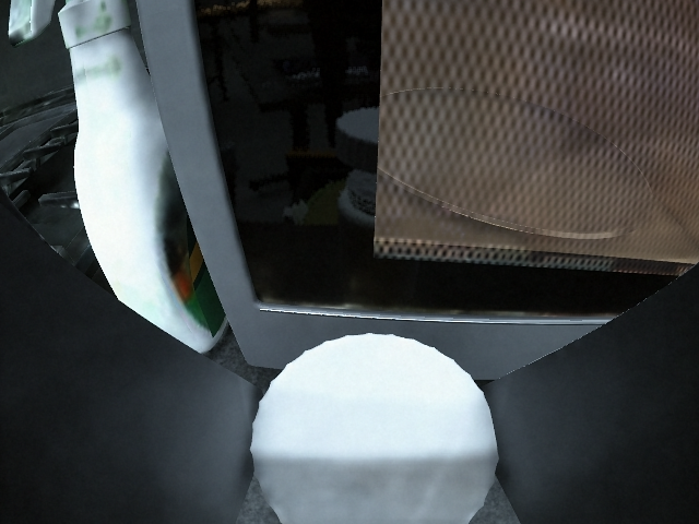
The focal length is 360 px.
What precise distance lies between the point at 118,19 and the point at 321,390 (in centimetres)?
16.8

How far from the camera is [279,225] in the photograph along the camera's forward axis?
0.420 feet

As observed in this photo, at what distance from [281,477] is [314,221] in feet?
0.285

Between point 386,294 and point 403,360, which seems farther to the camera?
point 386,294

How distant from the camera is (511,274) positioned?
0.135 meters

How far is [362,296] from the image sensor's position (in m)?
0.151

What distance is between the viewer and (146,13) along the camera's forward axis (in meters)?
0.073

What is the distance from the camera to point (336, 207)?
0.396 ft

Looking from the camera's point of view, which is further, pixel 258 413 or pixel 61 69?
pixel 61 69

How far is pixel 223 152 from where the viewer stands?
0.356 ft

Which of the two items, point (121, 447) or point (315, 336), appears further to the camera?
point (315, 336)

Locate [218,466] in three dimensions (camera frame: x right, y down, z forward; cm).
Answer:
(-2.0, 3.2, 4.7)

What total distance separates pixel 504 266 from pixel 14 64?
0.956 meters

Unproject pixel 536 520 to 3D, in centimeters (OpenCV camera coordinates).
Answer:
(3.1, 4.3, 4.4)

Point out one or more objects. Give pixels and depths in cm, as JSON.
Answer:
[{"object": "white bottle cap", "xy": [315, 460], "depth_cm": 6.0}, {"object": "stove grate", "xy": [56, 144], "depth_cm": 29.3}]

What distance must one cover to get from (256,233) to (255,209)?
11mm

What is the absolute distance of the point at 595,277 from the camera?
0.432 ft

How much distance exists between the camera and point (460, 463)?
60mm
